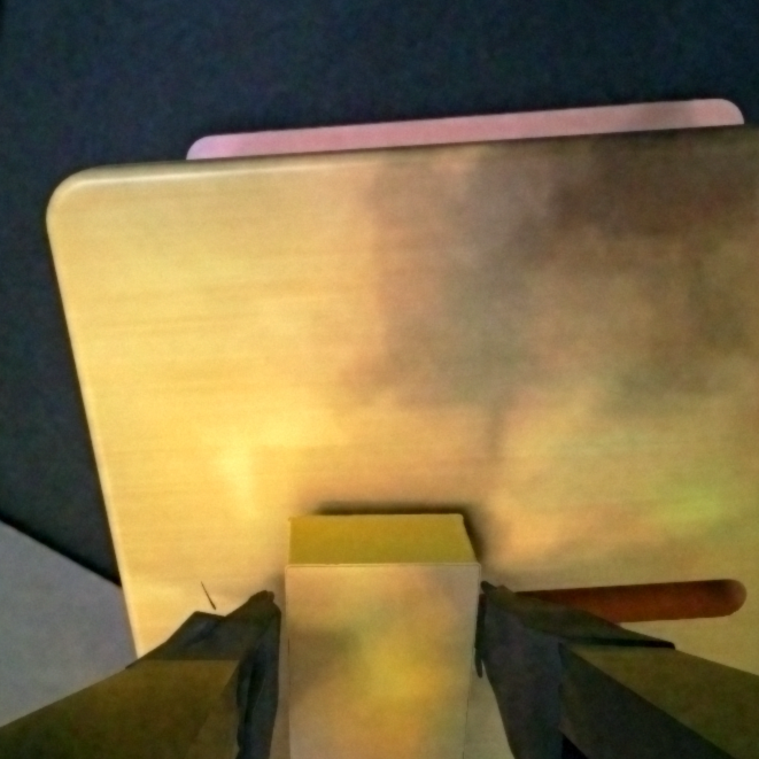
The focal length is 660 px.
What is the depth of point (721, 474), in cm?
10.2
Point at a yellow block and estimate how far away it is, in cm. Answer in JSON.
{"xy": [369, 606], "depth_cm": 8.4}
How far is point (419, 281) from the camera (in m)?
0.091
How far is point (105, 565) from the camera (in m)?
0.240
